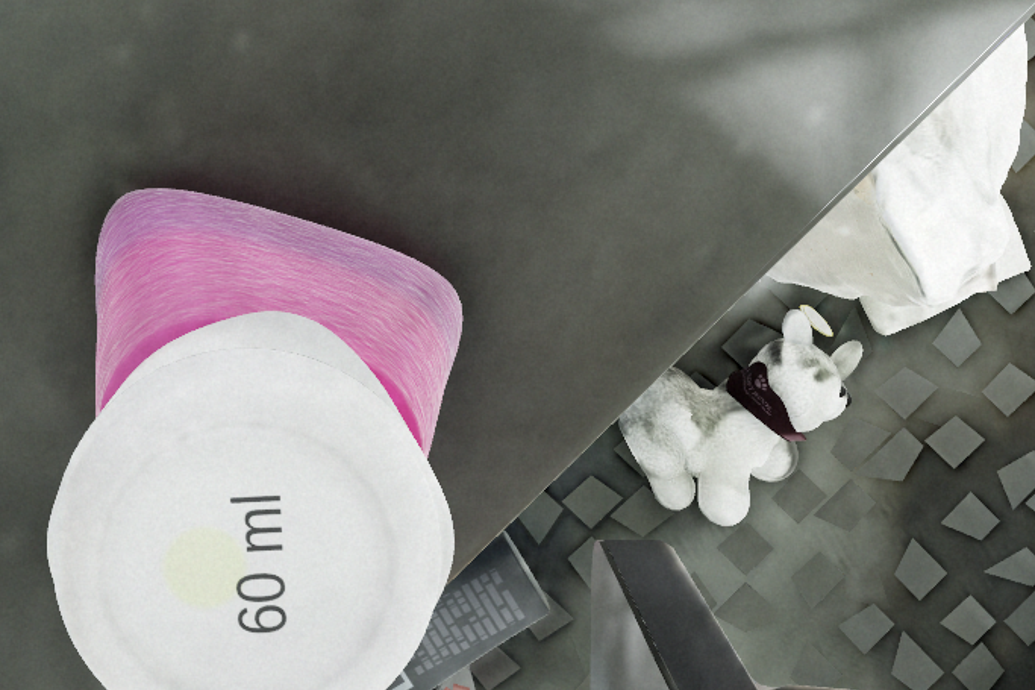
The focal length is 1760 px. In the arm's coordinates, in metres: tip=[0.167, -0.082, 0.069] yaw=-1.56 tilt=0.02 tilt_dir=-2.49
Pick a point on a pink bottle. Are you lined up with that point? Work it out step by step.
Pink bottle: at (294, 489)
Going straight down, the gripper lands at: (280, 595)
Offset right in the picture ≈ 0.001 m
Offset up in the picture ≈ 0.011 m
Picture right, in the arm's axes = (cos(yaw), sin(yaw)) = (cos(-1.56), sin(-1.56)) = (0.011, -1.000)
Picture up, in the arm's axes = (-sin(yaw), cos(yaw)) = (1.000, 0.011)
Move = offset right × picture right + offset up × picture up = 0.001 × (0.011, -1.000) + 0.011 × (1.000, 0.011) = (0.011, -0.001) m
Target = tip + move = (0.167, -0.082) + (0.011, -0.001) = (0.178, -0.083) m
Distance to move = √(0.011² + (-0.001)²) = 0.011 m
Lined up (within 0.02 m)? 0.011 < 0.02, so yes
